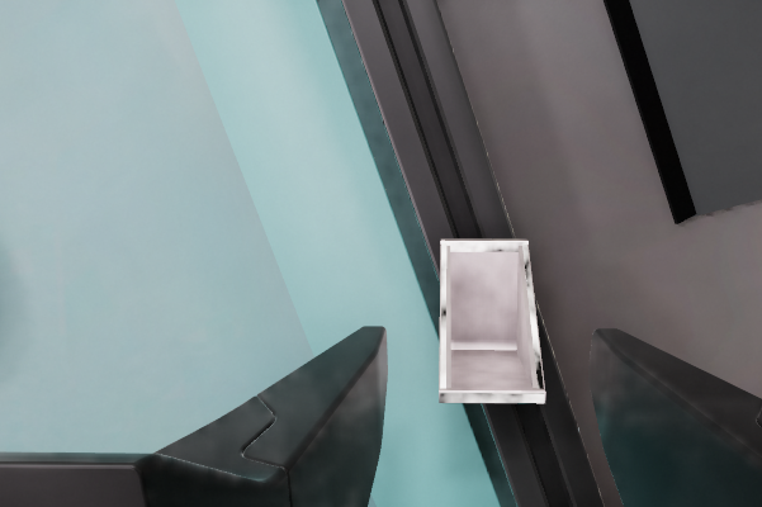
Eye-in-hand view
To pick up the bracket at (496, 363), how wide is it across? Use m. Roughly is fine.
about 0.02 m
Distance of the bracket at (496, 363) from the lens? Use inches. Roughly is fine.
about 5 in
